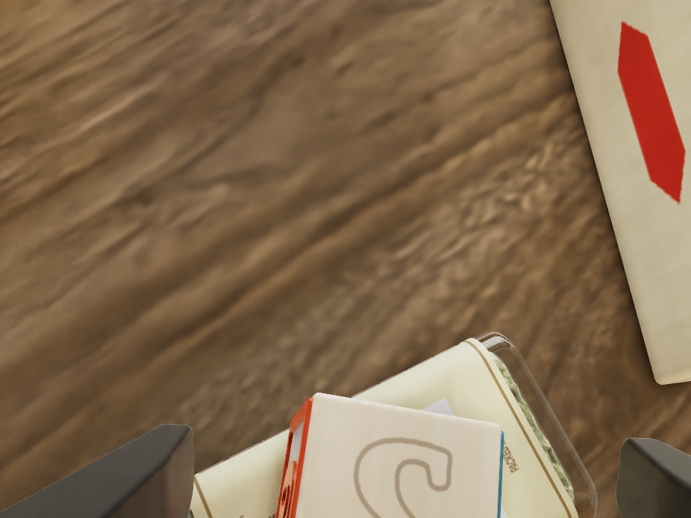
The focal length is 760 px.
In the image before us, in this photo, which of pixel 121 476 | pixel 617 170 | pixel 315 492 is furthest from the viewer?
pixel 617 170

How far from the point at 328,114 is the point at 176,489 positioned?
0.458ft

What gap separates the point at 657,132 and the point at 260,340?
114 millimetres

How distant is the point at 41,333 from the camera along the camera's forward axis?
7.29 inches

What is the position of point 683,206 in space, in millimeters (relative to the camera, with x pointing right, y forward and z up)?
(82, 183, 13)

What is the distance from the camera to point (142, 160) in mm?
203

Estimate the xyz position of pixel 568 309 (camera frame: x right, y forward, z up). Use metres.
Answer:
(0.061, 0.207, -0.014)

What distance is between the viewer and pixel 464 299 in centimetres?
20.4

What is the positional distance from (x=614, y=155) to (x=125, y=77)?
0.140 m

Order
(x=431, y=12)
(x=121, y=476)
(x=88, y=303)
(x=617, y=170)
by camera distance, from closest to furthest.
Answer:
(x=121, y=476), (x=88, y=303), (x=617, y=170), (x=431, y=12)

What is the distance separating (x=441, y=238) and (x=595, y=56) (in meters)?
0.071

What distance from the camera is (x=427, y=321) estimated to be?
7.88 inches

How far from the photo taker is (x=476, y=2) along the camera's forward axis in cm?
23.7

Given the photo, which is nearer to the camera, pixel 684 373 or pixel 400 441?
pixel 400 441

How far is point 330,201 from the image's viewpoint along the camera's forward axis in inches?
8.16

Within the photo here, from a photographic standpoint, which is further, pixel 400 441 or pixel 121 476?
pixel 400 441

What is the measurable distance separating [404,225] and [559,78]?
0.073 meters

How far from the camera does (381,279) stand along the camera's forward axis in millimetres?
202

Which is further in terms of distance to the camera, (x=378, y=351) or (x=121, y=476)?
(x=378, y=351)

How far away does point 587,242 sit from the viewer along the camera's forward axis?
0.704 feet

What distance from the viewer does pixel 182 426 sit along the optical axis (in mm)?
104

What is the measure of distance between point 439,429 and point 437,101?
0.423 ft

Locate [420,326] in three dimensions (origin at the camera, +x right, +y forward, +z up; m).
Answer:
(0.020, 0.199, -0.018)
